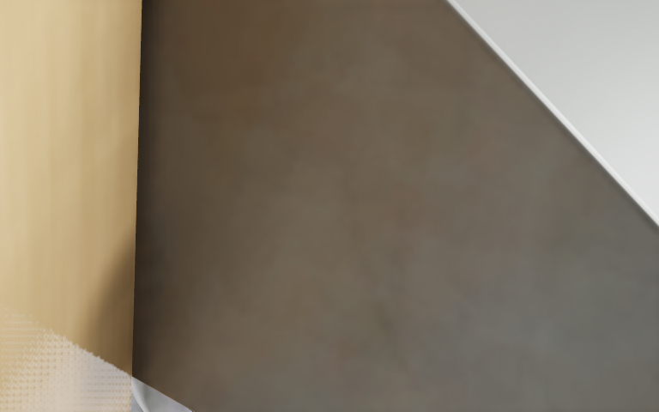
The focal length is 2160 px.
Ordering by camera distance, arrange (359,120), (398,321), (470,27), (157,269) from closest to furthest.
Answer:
1. (470,27)
2. (359,120)
3. (398,321)
4. (157,269)

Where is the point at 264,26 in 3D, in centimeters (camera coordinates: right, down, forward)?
(-1.5, -4.3, 51.6)

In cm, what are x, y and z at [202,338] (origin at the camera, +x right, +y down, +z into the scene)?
(-3.7, 3.8, 62.1)

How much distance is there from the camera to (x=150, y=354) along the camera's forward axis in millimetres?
642

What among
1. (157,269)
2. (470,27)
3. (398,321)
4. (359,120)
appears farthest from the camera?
(157,269)

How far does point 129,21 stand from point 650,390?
0.16m

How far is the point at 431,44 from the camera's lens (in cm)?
48.9

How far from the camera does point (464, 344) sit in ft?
1.82

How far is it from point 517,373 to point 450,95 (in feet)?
0.29

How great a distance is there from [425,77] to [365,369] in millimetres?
117

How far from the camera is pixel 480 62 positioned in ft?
1.59

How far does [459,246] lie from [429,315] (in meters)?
0.03

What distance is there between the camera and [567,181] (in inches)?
19.44

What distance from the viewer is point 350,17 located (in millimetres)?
497

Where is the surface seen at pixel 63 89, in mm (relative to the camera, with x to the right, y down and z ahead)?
(-63, -28, 512)

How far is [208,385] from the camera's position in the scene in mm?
636

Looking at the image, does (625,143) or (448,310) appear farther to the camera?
(448,310)

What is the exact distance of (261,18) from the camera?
0.52m

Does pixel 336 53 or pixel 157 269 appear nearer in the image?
pixel 336 53

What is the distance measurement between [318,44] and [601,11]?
6.6cm

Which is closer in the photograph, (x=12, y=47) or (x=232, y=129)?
(x=12, y=47)

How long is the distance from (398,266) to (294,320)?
0.169 feet

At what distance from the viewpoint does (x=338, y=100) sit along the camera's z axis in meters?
0.52
